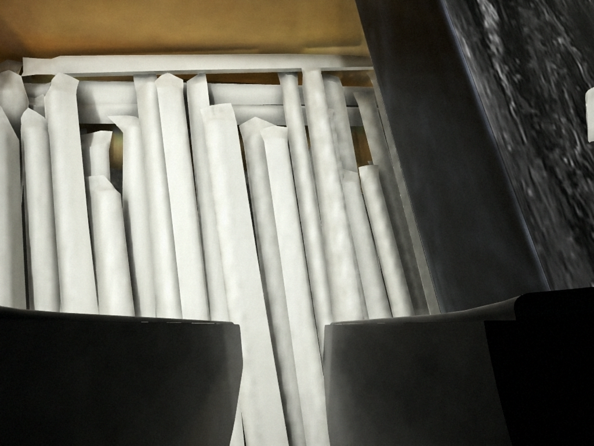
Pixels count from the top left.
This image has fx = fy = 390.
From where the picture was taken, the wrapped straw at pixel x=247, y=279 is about 18.7 centimetres away.
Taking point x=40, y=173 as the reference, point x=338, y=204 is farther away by 3.5 centimetres.
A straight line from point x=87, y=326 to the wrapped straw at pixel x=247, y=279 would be 16.4 centimetres long.
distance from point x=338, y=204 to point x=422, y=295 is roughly 6.5 centimetres
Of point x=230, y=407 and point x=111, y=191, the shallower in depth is point x=230, y=407.
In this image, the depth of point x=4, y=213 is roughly 16.0 centimetres.
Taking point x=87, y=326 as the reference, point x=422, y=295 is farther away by 18.4 centimetres.
